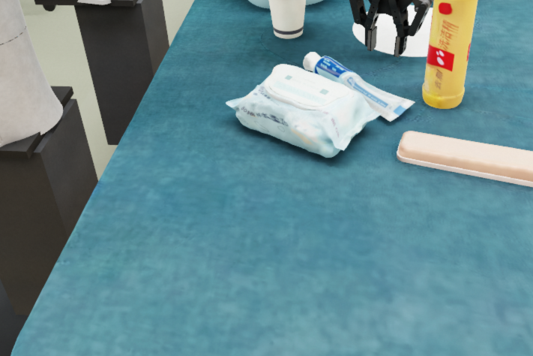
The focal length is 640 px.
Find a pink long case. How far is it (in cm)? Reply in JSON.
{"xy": [510, 166], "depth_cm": 79.9}
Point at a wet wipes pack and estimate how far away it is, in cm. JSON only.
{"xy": [316, 98], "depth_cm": 85.2}
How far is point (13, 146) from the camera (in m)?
0.875
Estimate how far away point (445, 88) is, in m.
0.924
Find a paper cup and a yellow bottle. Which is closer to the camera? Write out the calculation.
Paper cup: at (290, 16), depth ~ 110.9 cm
Yellow bottle: at (450, 40), depth ~ 87.9 cm
Comparison: 87.9 < 110.9
Answer: yellow bottle
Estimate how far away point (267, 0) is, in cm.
122.0
